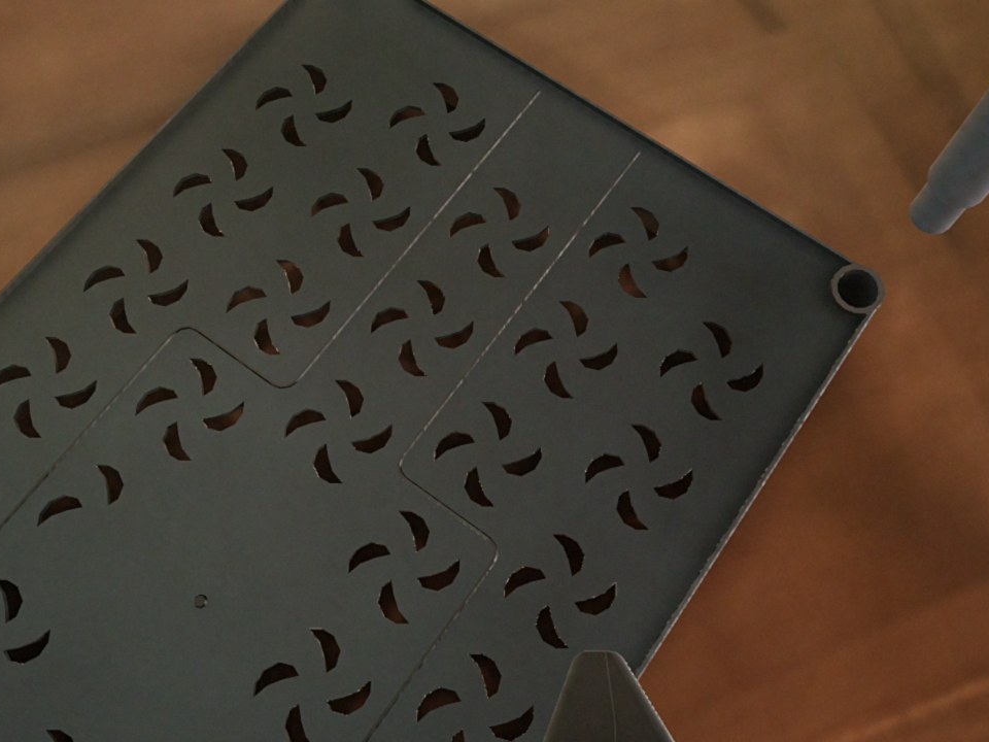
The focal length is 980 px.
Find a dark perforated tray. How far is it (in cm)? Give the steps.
Pixel: (191, 629)
Edges: (23, 268), (644, 669)
Size in pixels = √((644 - 23)² + (669 - 268)²) = 739 px
Real size ≈ 22.2 cm
Distance = focal length × real size / size in pixels = 980 × 22.2 / 739 = 29.4 cm
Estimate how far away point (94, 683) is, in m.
0.265
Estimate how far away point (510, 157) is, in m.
0.320
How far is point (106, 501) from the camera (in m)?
0.281
